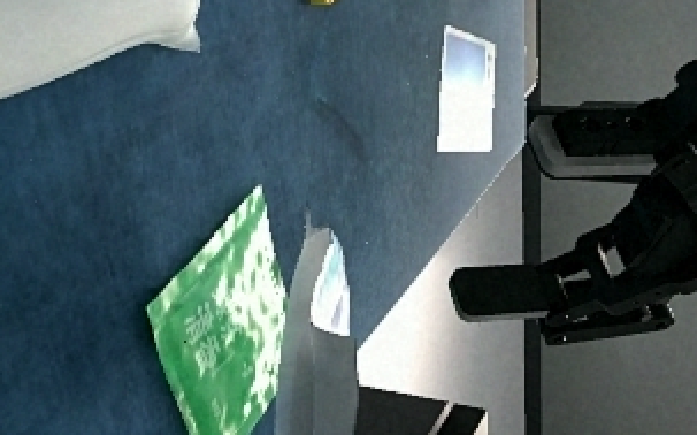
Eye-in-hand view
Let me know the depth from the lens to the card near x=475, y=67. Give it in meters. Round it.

0.68 meters

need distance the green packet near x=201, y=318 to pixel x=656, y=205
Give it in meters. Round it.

0.18 meters

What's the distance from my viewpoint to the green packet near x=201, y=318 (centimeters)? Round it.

34 centimeters

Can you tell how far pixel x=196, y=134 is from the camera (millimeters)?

337 millimeters

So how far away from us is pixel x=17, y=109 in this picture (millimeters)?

250 millimeters

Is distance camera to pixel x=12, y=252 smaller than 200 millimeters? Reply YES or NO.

NO

